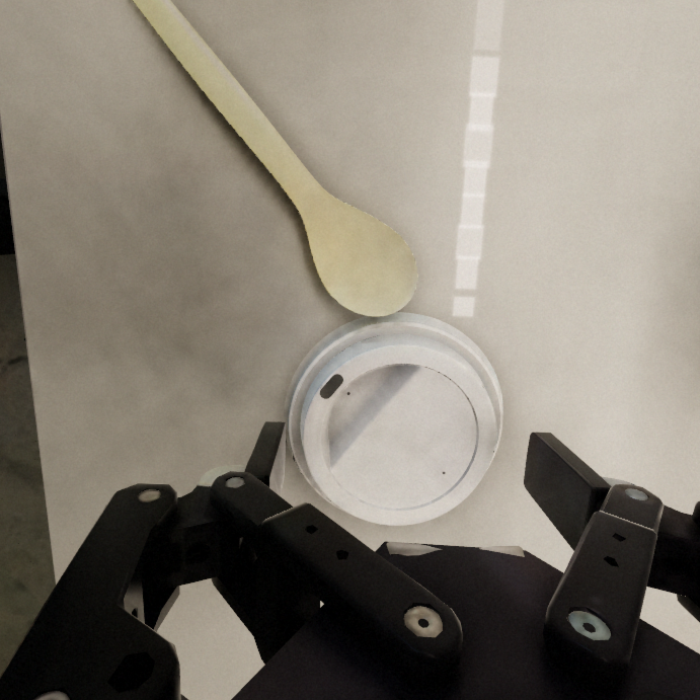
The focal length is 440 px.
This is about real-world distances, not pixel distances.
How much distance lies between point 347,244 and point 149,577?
123mm

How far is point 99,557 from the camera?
0.274 feet

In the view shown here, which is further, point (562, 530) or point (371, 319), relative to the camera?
point (371, 319)

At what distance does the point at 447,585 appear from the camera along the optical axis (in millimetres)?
85

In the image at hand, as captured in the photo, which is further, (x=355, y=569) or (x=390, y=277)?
(x=390, y=277)

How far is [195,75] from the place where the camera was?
150 mm

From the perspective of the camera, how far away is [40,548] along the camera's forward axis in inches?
47.59

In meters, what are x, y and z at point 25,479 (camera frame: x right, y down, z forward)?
(-0.829, 0.328, 1.158)

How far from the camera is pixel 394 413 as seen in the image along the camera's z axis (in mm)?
173

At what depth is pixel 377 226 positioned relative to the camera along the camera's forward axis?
166 millimetres

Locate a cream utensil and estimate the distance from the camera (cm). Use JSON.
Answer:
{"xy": [376, 255], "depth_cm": 17.1}

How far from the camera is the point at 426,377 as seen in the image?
169mm

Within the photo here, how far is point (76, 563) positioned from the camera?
82 millimetres

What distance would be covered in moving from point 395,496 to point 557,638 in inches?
4.49

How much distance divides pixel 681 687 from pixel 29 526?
4.884 ft

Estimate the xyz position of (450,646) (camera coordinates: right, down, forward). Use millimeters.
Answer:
(14, 42, 65)

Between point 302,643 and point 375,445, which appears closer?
point 302,643

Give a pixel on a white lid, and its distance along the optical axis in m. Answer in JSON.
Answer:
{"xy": [424, 371], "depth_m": 0.168}

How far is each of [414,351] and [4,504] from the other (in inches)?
55.92
